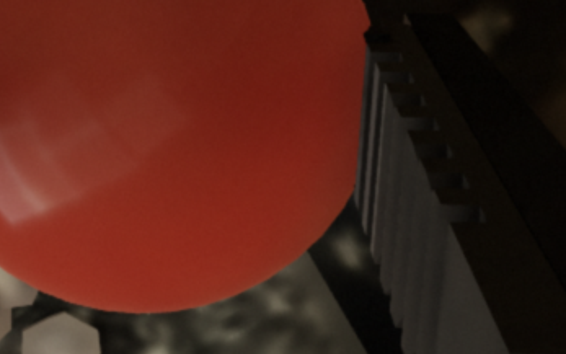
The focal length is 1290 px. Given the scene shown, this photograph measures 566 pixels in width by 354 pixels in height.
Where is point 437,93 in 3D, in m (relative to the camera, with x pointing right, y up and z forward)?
(0.010, 0.005, 0.081)

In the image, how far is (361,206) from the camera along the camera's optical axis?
9.3cm

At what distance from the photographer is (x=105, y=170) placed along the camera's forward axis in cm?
8.6

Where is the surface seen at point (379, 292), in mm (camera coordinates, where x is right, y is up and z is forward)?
(15, -18, 199)

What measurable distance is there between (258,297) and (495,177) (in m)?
0.137

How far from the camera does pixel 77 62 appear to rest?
3.30 inches

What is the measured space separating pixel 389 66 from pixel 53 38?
22 millimetres

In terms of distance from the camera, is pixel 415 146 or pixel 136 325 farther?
pixel 136 325

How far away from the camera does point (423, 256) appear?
2.83 inches

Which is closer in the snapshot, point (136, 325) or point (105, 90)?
point (105, 90)

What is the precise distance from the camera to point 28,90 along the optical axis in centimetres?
8.5

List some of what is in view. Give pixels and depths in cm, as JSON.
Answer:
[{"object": "red rounded dome", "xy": [70, 98], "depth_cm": 8.4}]

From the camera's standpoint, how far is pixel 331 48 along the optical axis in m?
0.089

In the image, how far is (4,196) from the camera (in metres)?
0.089

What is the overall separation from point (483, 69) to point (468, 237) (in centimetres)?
2.5

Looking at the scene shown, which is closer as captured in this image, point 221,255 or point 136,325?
point 221,255

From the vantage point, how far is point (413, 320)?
74 millimetres
